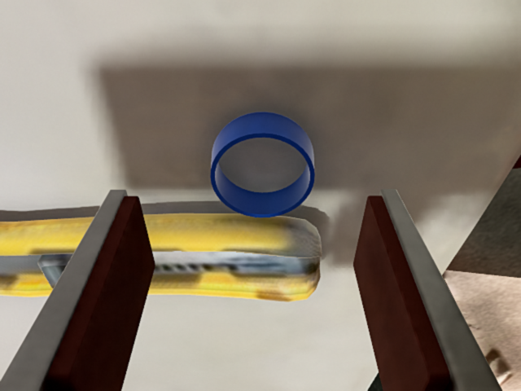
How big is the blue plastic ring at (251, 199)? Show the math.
Actual size: about 3.4 cm
Edge pixels: (262, 111), (262, 217)
Apparent size = 217 - 111 = 106 px
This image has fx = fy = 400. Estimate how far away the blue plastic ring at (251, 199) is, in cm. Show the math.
Distance from the camera = focal length * actual size / apparent size = 400 * 3.4 / 106 = 12.8 cm
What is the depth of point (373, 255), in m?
0.084
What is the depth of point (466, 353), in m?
0.057
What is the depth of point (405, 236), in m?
0.076
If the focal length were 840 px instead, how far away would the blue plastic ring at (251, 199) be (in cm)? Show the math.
Distance from the camera = focal length * actual size / apparent size = 840 * 3.4 / 106 = 26.9 cm
